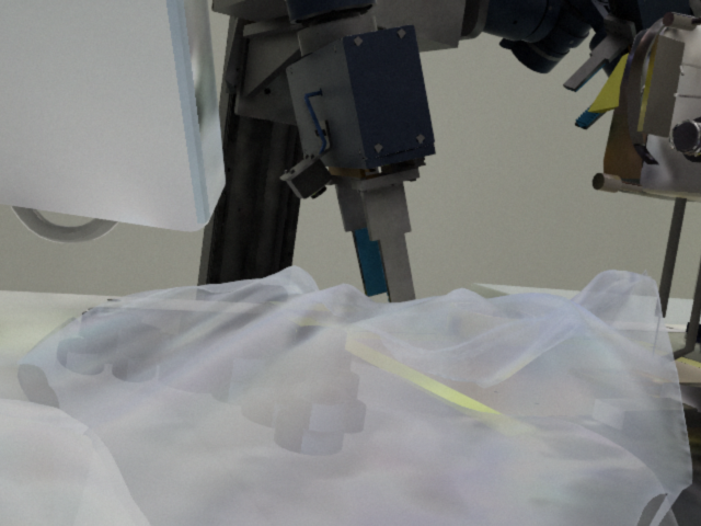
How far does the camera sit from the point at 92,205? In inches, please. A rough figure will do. Estimated at 11 inches.
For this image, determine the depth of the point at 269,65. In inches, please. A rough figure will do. The point at 269,65 sits about 42 inches away.
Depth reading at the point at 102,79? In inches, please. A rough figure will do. I'd say 9 inches.
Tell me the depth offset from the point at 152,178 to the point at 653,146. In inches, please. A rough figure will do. 12 inches more distance.
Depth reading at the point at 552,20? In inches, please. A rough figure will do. Somewhere near 46 inches.
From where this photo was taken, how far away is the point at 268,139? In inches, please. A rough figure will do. 47 inches from the camera.
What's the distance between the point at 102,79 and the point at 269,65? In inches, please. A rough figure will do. I'd say 34 inches.
